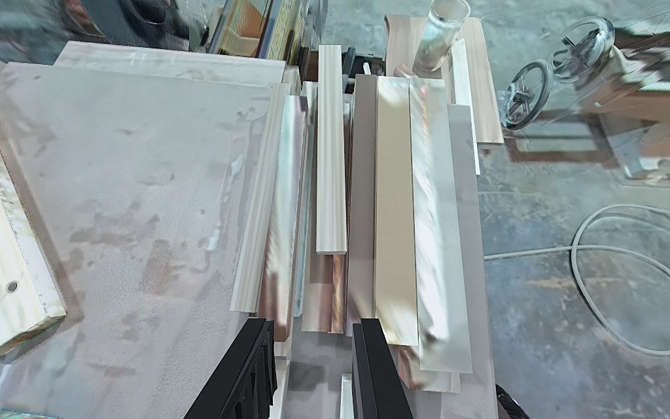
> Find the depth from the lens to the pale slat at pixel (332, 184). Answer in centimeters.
17.5
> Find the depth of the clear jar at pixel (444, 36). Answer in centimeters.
64.7
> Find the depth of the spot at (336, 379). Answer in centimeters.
19.9
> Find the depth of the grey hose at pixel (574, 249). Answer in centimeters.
105.8
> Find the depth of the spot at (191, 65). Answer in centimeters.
32.9
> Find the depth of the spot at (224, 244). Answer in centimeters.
23.3
